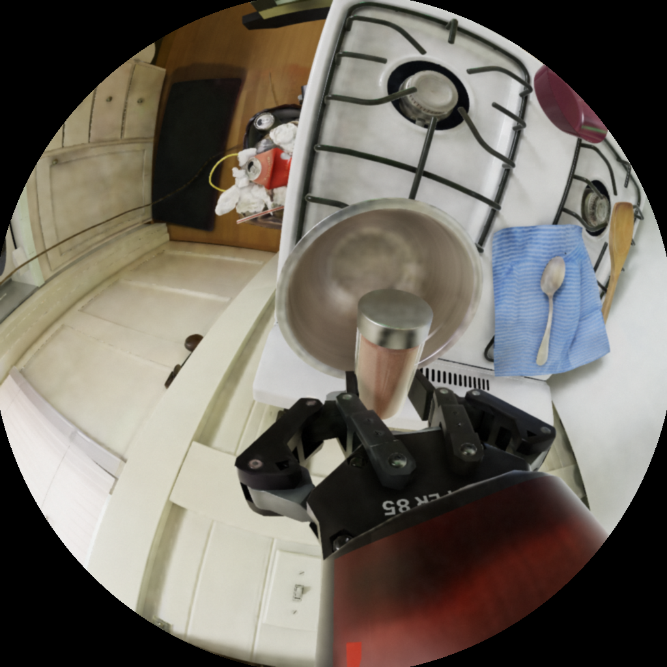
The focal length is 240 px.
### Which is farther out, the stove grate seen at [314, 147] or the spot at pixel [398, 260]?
the spot at pixel [398, 260]

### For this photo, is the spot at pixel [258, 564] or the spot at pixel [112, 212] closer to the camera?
the spot at pixel [258, 564]

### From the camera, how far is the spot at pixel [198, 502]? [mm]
212 mm

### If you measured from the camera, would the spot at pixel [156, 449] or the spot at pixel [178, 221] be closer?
the spot at pixel [156, 449]

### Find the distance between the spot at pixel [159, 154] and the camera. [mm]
824 mm

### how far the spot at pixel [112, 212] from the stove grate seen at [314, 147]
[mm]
1357 mm

